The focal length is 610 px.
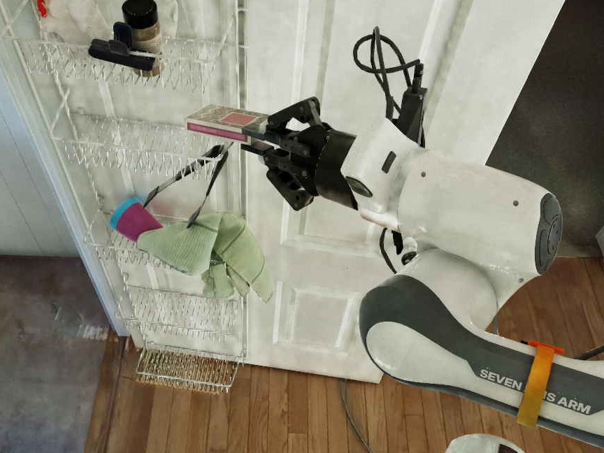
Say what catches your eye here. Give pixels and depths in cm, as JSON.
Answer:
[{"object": "patterned box", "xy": [222, 128], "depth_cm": 72.7}, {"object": "dark bag clip", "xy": [121, 52], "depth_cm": 75.5}, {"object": "green cloth", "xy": [232, 236], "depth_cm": 117.0}]

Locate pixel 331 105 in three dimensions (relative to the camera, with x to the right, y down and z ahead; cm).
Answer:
(4.6, -19.3, 97.8)

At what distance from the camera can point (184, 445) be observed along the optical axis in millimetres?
1788

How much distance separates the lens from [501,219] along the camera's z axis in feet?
1.746

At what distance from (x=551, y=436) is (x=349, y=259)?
100.2 cm

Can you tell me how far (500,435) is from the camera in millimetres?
1881

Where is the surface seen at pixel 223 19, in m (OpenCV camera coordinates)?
(-0.113, -0.297, 0.863)

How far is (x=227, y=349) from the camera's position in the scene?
1845mm

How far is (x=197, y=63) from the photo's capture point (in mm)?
935

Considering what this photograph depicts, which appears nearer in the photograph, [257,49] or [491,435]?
[491,435]

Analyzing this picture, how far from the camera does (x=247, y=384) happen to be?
1905 millimetres

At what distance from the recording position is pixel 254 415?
185.4cm

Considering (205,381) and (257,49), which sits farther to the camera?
(205,381)

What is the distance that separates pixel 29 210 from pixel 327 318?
1007 millimetres

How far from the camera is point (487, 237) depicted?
21.29 inches

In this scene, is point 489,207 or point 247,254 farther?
point 247,254

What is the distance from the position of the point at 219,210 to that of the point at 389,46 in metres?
0.538

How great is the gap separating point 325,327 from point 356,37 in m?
0.945
